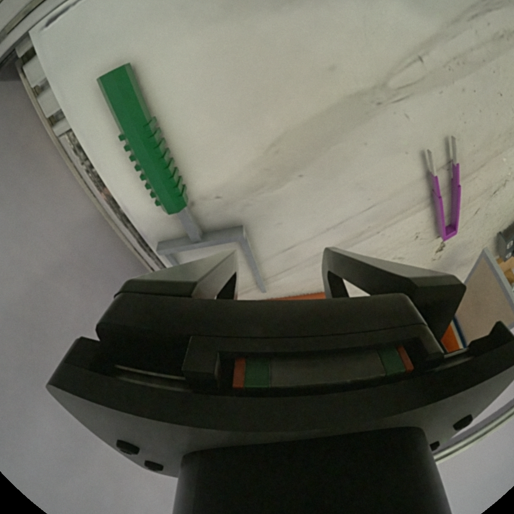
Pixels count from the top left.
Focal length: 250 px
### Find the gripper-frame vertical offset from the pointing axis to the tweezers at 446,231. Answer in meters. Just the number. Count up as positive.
-0.033

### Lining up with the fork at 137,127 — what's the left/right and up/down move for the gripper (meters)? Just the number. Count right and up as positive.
[-0.083, +0.072]

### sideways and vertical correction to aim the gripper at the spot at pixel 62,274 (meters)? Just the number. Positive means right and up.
[-0.187, -0.036]

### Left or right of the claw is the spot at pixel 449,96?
right

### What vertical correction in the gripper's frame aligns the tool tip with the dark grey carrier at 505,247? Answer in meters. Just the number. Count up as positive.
-0.071

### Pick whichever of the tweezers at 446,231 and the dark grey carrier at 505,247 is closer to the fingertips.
tweezers

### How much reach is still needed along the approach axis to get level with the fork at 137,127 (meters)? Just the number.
0.023

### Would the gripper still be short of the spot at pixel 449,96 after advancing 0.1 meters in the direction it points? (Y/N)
N

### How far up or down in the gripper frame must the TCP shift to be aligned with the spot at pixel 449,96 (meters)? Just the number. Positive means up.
+0.106

